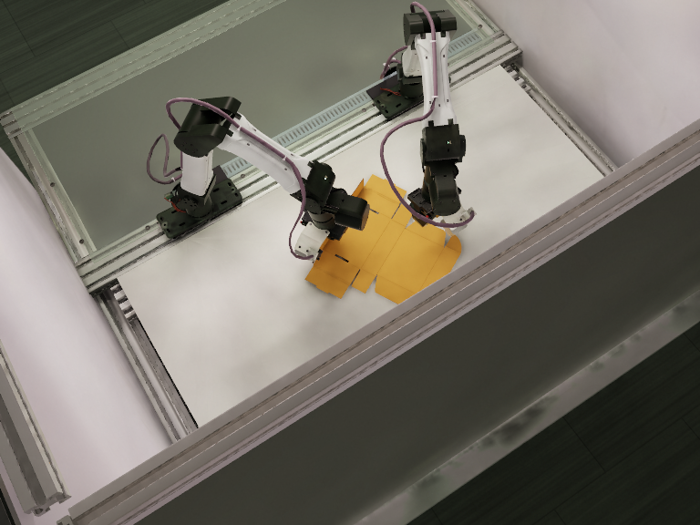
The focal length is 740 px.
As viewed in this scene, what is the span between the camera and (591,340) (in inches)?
50.48

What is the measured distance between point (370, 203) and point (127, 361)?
2.173 feet

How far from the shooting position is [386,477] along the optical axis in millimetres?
1187

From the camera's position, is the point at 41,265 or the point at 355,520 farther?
the point at 355,520

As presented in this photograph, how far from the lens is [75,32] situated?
3040 mm

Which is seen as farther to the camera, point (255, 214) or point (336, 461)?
point (255, 214)

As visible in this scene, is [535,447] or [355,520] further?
[535,447]

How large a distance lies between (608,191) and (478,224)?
3.367 feet

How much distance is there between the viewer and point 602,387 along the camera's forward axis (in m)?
1.567

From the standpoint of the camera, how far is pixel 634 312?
130.7 cm

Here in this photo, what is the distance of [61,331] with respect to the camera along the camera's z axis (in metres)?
1.149

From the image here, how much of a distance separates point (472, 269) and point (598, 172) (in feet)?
4.036

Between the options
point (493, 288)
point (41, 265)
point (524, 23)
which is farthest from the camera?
point (524, 23)

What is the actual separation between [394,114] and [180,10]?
1.624 m

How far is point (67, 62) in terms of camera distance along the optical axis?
117.11 inches

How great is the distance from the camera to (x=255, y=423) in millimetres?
604

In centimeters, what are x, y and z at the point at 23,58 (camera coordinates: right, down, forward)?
(-132.7, -82.7, 299.2)

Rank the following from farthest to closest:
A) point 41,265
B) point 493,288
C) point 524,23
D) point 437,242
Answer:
1. point 524,23
2. point 437,242
3. point 41,265
4. point 493,288

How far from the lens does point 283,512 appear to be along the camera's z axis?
2.977ft

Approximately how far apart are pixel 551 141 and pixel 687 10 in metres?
0.482

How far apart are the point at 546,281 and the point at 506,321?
0.067 meters

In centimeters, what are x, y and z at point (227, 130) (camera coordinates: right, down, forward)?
(-22.2, -23.8, 133.3)

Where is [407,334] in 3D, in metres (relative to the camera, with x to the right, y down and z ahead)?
(0.050, 0.062, 0.631)
